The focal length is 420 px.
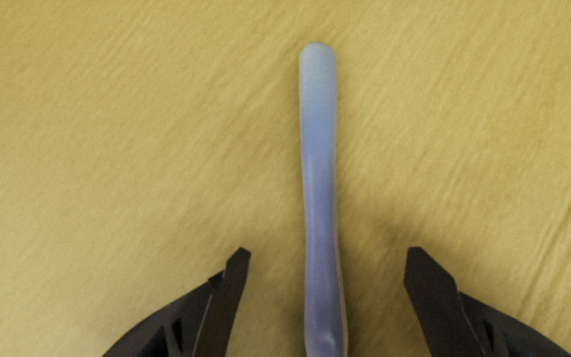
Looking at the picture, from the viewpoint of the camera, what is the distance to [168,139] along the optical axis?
0.167 m

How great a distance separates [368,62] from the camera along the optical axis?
0.177 meters

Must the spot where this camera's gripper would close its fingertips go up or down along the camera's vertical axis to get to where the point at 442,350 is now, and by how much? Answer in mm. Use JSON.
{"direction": "down", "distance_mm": 18}

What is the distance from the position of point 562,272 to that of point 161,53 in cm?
17.8

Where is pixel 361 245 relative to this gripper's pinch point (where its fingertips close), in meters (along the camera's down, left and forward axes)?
(0.005, -0.020, 0.043)

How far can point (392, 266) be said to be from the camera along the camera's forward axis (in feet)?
0.511

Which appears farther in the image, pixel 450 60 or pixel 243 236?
pixel 450 60

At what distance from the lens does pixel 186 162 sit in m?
0.164

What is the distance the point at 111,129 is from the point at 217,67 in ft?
0.161

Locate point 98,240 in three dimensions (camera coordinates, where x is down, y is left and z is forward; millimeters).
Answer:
(23, 69, 156)

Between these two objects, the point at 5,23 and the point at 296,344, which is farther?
the point at 5,23

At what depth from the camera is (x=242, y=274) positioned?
4.28 inches

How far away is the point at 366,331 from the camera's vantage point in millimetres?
150

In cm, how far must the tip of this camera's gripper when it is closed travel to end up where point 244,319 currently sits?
5.2

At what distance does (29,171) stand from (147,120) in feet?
0.158

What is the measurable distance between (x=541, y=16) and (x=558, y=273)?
0.359ft

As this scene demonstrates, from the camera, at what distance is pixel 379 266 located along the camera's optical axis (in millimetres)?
156

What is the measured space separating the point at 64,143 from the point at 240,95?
0.071m

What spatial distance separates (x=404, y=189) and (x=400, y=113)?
3.1 centimetres

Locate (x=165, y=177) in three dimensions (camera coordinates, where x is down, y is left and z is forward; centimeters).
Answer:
(-0.1, 4.6, 16.3)

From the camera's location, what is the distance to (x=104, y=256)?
15.5 cm

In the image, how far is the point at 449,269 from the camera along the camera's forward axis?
0.156 m

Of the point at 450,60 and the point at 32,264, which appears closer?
the point at 32,264

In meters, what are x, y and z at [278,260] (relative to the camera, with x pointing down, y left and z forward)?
(0.030, 0.002, 0.156)

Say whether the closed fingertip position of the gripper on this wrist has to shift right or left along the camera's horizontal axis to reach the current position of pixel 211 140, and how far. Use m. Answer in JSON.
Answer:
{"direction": "left", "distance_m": 0.037}
